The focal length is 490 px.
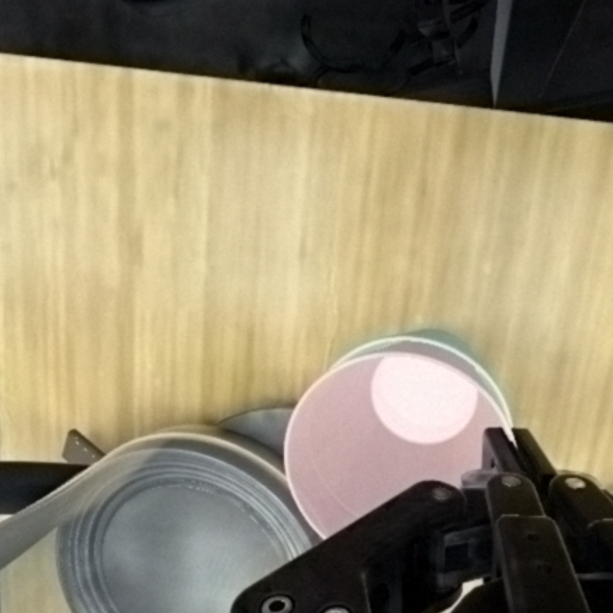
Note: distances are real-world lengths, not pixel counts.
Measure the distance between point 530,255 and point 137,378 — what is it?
0.757ft

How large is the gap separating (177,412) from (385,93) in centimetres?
36.8

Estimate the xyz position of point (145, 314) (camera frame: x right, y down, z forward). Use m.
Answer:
(-0.081, 0.008, 0.303)

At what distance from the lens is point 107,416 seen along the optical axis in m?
0.322

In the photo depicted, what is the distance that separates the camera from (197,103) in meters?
0.276

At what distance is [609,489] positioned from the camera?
0.220 metres

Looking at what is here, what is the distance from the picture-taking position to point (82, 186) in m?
0.306

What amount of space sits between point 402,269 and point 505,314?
0.186ft

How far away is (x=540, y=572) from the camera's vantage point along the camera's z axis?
2.80 inches

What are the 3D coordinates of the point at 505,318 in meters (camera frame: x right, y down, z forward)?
(0.104, 0.008, 0.231)

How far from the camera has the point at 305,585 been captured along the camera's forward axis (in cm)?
8.3

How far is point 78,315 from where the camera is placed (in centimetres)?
31.9

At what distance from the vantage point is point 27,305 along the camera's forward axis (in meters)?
0.330

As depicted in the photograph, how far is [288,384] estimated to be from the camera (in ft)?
0.910

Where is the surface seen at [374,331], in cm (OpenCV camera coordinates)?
(4.1, 1.5, 25.6)
